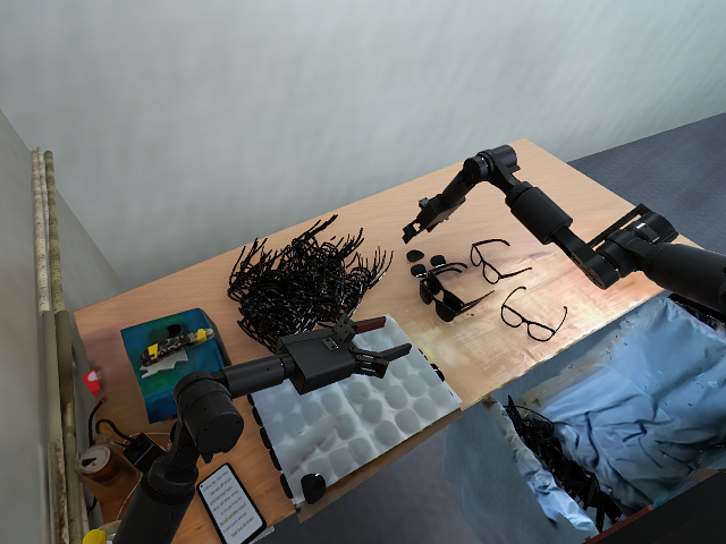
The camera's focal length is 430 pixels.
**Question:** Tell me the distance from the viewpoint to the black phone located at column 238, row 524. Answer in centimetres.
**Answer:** 84.6

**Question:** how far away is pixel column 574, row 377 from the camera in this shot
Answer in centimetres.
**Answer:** 137.4

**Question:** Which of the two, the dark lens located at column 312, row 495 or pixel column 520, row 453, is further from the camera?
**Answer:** pixel column 520, row 453

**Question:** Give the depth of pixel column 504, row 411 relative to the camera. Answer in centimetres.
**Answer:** 100.1

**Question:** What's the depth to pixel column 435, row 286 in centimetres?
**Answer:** 117.2

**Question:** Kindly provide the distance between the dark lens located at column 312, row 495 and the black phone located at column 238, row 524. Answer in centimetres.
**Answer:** 16.4

